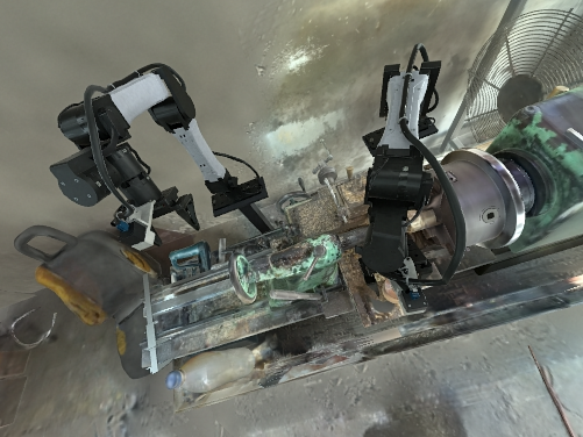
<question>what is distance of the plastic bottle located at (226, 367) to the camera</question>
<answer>About 60.6 centimetres.</answer>
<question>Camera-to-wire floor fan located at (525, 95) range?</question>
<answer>It's 105.2 centimetres away.</answer>
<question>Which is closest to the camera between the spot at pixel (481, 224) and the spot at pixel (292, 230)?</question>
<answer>The spot at pixel (481, 224), it seems.</answer>
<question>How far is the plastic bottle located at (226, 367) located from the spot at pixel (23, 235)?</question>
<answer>My estimate is 157.4 centimetres.</answer>
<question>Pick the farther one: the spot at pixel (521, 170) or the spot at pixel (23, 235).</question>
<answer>It's the spot at pixel (23, 235).</answer>
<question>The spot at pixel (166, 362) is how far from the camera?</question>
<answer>61.4 centimetres or so.</answer>
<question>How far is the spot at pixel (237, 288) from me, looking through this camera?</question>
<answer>Close to 48.5 centimetres.</answer>
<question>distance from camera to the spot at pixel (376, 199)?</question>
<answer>39.3 centimetres, roughly.</answer>
